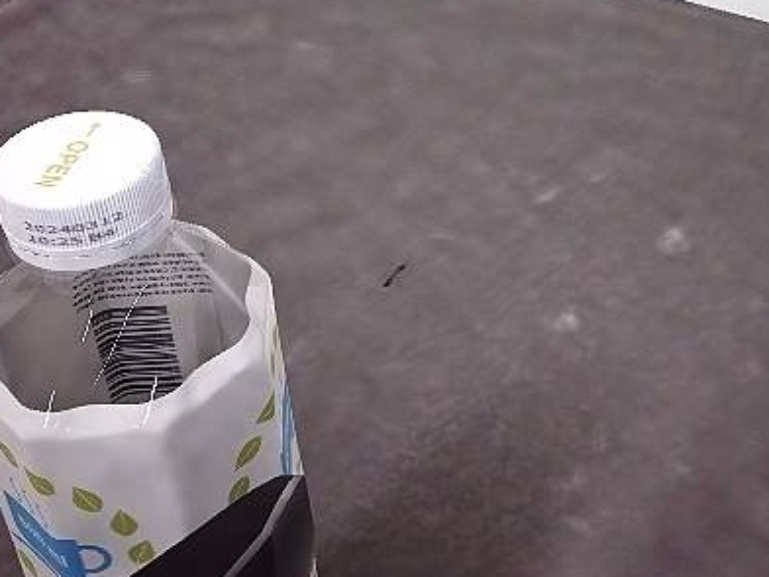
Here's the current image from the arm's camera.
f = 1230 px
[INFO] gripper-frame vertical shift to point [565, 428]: 0.162 meters down.
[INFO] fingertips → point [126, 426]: 0.127 meters.
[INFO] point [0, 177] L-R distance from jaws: 0.101 meters left.
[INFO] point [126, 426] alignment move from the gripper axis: 0.081 meters left, 0.045 meters down.
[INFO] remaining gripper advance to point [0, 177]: 0.095 meters.
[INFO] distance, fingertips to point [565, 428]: 0.324 meters.
